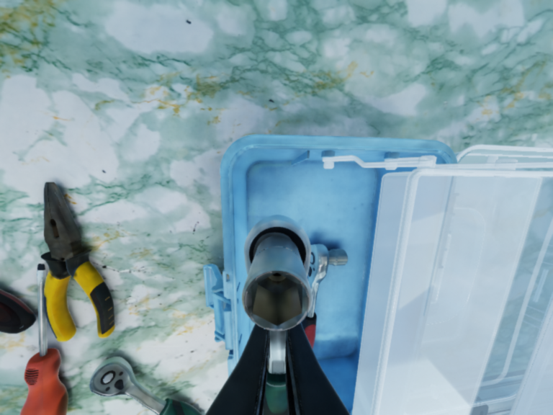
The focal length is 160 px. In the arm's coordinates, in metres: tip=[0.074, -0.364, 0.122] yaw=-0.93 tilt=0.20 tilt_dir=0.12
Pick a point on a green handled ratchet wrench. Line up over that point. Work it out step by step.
Green handled ratchet wrench: at (118, 380)
Going straight down, the gripper lands at: (269, 245)
Gap right in the picture ~ -0.165 m
Gap up in the picture ~ -0.146 m
Picture right, in the arm's axes = (cos(yaw), sin(yaw)) = (cos(-0.93), sin(-0.93)) = (0.598, -0.802)
Picture up, in the arm's axes = (-sin(yaw), cos(yaw)) = (0.802, 0.598)
Move = gap right * picture right + gap up * picture up = -0.165 * (0.598, -0.802) + (-0.146) * (0.802, 0.598) = (-0.216, 0.045) m
Target = tip + move = (0.074, -0.364) + (-0.216, 0.045) = (-0.142, -0.319) m
Distance to move = sqrt((-0.216)**2 + 0.045**2) = 0.221 m
Lined up before moving (within 0.02 m)? 0.221 >= 0.02, so no
